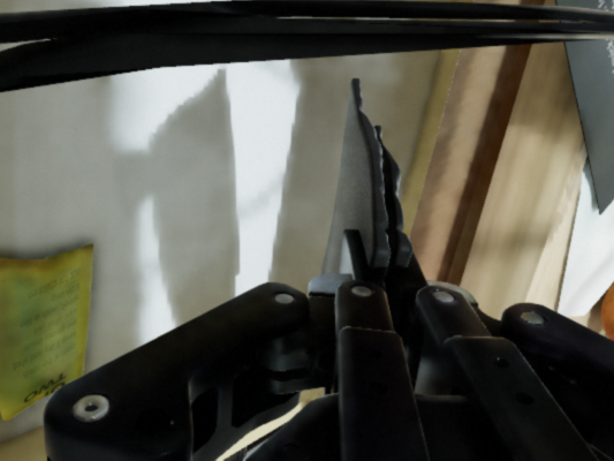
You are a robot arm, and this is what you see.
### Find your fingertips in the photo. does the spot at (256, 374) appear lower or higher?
Lower

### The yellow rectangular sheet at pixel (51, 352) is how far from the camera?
31.6 centimetres

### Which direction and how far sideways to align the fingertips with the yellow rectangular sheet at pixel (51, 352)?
Left by 16.7 centimetres

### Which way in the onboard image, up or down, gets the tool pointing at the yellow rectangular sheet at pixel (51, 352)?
Down

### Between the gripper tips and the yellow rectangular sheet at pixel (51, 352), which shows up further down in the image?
The yellow rectangular sheet at pixel (51, 352)

